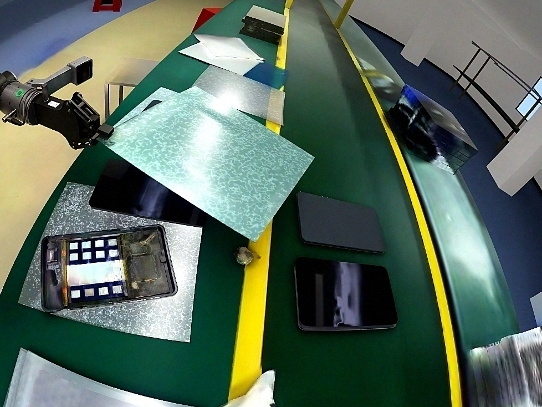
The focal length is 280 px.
Prompt: depth from camera for the white sheets at pixel x=237, y=66
Answer in cm. Just the number.
Response: 82.9

Prompt: I'm trying to figure out if point x=307, y=62 or point x=8, y=296 is closer to the camera. Which?
Response: point x=8, y=296

Prompt: does the black phone at pixel x=356, y=286 sit closer to the lens than the tablet at pixel x=364, y=229 does
Response: Yes

Prompt: Where along the depth axis is point x=155, y=159, counting from the camera, in cm? Just the number.
Response: 34.3

Prompt: the depth at point x=346, y=208, in cm? Just the number.
Response: 57.6

Prompt: What distance separates point x=234, y=350 from the camera, in cm? Just the number.
Response: 34.0

